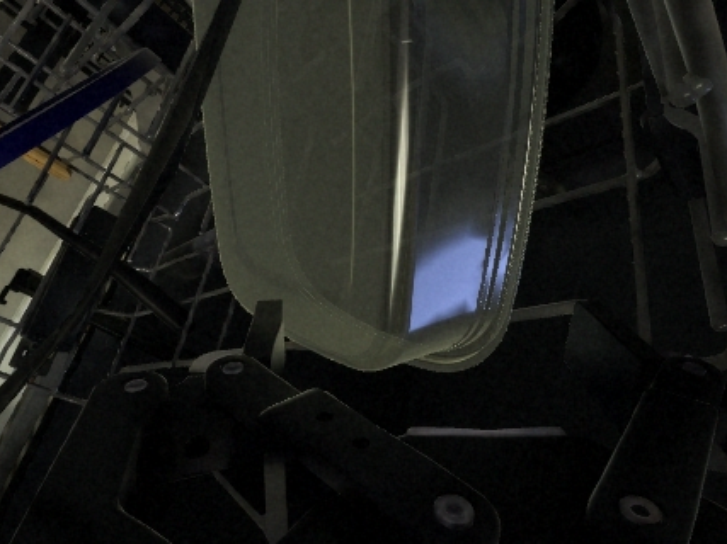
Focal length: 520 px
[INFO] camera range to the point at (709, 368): 11.6 cm
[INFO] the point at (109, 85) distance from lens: 22.4 cm
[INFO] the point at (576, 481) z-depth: 8.6 cm
